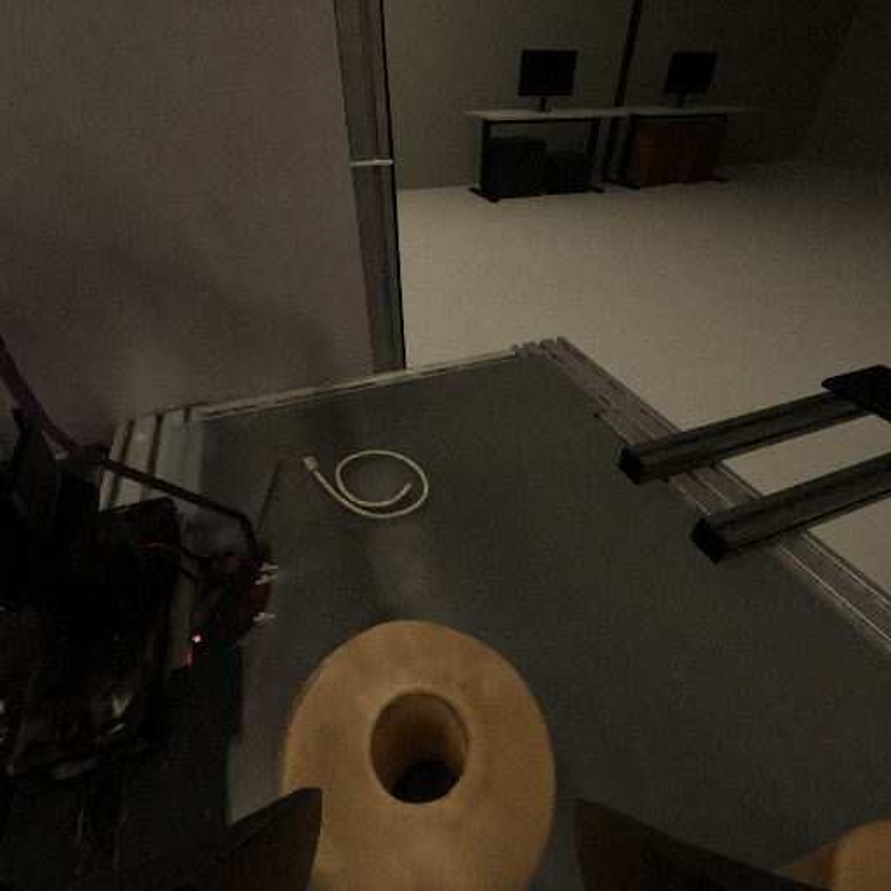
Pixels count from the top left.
the spot at [355, 656] observed depth (m) = 0.219
end effector lateral offset to the spot at [355, 656] (m) = 0.045 left
gap fingertips the spot at [519, 554] (m) = 0.284
L/R offset from the jaws to the spot at [486, 629] (m) = 0.028 right
the spot at [486, 629] approach depth from the fingertips (m) = 0.206
